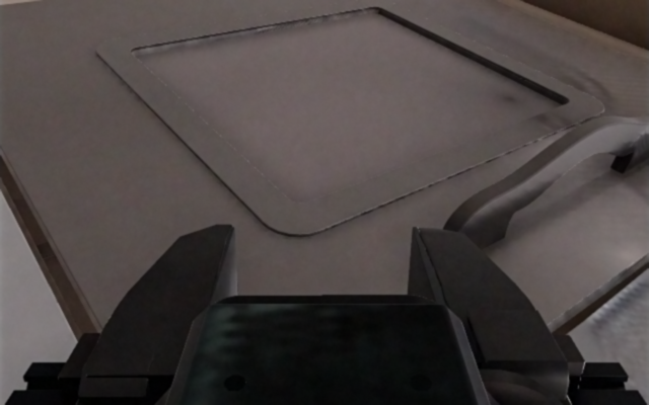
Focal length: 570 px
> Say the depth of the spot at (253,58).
304 mm.
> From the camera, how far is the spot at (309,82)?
286 mm.
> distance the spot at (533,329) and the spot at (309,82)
217 mm.
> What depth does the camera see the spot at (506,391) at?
74 mm.
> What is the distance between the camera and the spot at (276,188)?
205 mm.
